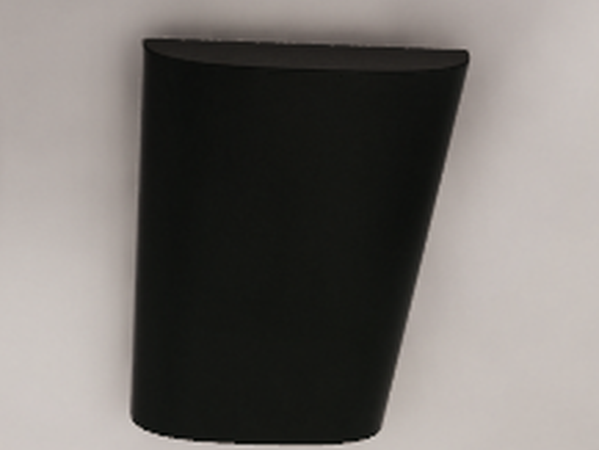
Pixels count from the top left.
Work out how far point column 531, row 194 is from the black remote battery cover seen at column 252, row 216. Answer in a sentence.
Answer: In the real scene, point column 531, row 194 and the black remote battery cover seen at column 252, row 216 are separated by 39 mm, point to point.
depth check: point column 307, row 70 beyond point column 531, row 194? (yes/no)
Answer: no
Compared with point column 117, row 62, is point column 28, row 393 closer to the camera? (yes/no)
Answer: no
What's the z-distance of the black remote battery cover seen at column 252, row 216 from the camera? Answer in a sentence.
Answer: Measured from the camera, the black remote battery cover seen at column 252, row 216 is 142 mm away.
